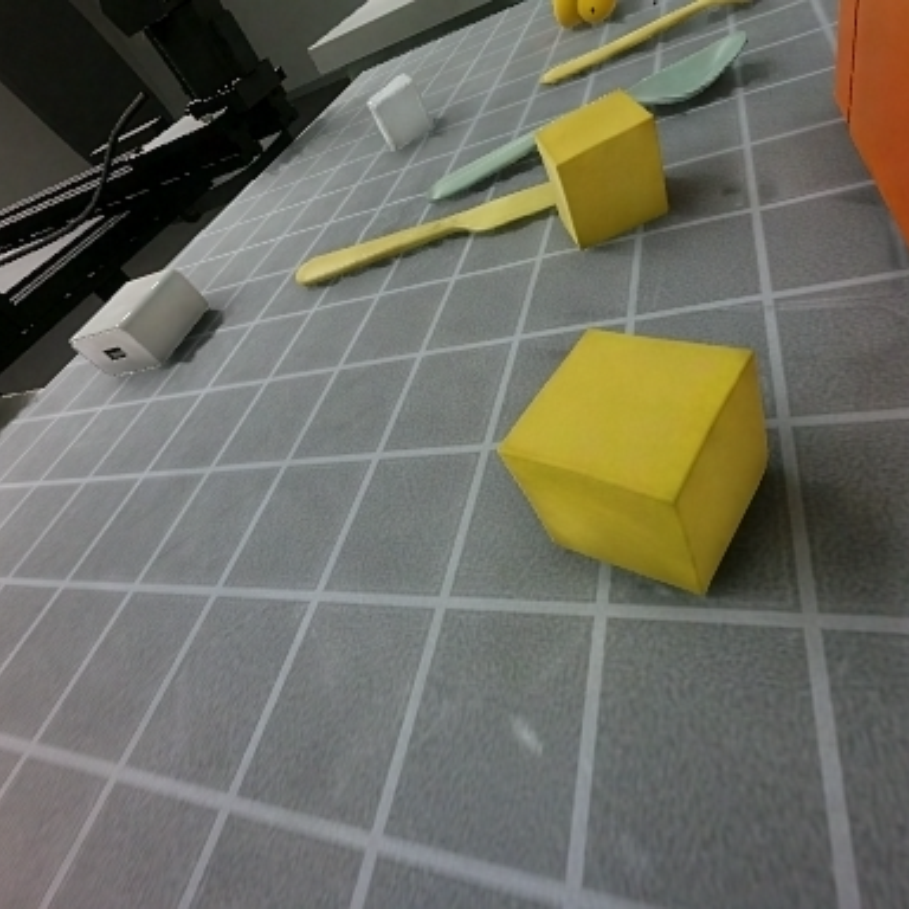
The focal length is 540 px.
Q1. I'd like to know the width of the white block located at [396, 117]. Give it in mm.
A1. I'd put it at 35 millimeters.

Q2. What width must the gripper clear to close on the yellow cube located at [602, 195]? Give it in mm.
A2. 42 millimeters or so.

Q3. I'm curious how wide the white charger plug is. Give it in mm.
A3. 67 millimeters

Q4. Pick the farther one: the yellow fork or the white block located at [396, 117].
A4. The white block is the more distant one.

